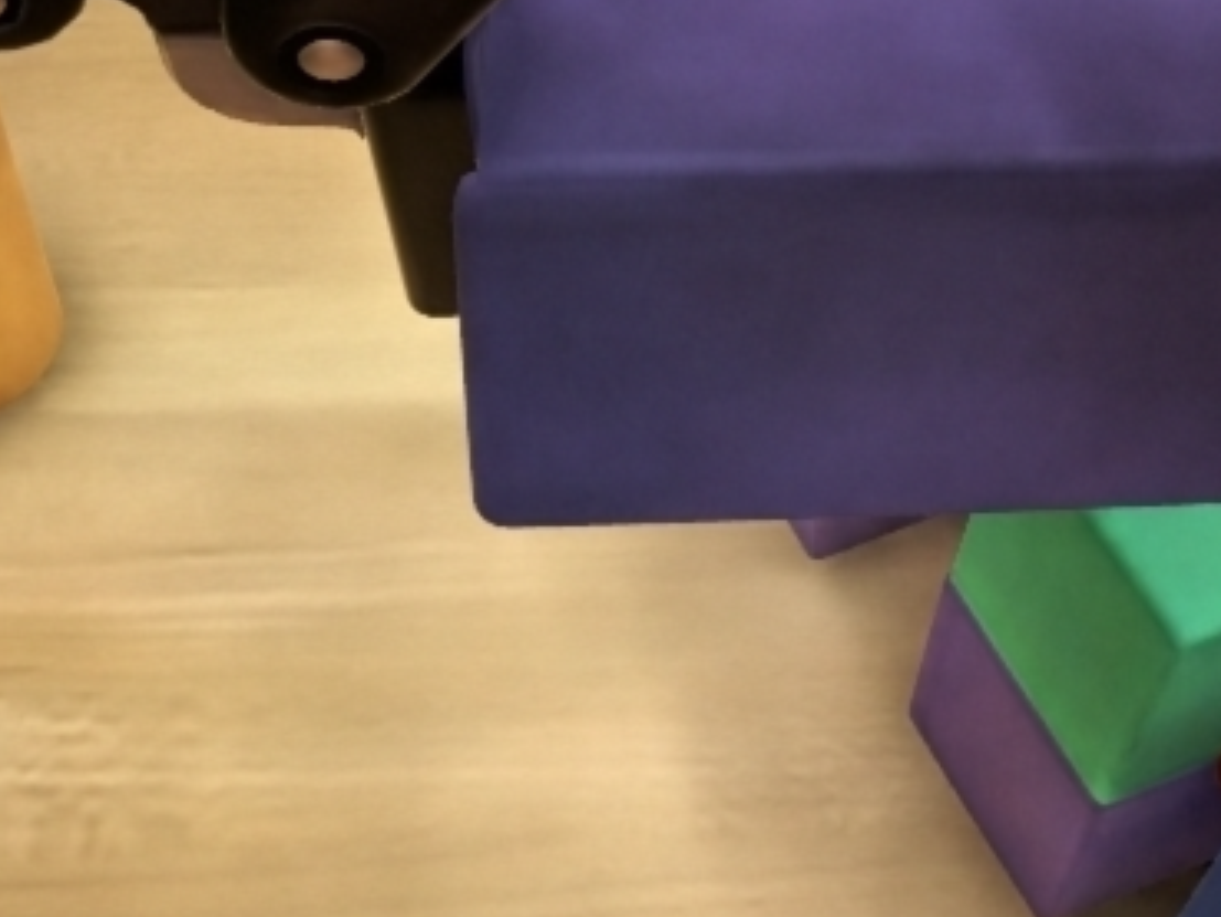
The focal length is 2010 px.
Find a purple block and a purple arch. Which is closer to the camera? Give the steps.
Purple block: pixel (1196, 240), depth ≈ 13.7 cm
Purple arch: pixel (994, 716), depth ≈ 26.5 cm
Comparison: 13.7 < 26.5
Closer to the camera: purple block
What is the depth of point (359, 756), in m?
0.29
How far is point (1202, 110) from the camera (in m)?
0.13
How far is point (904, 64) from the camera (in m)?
0.14
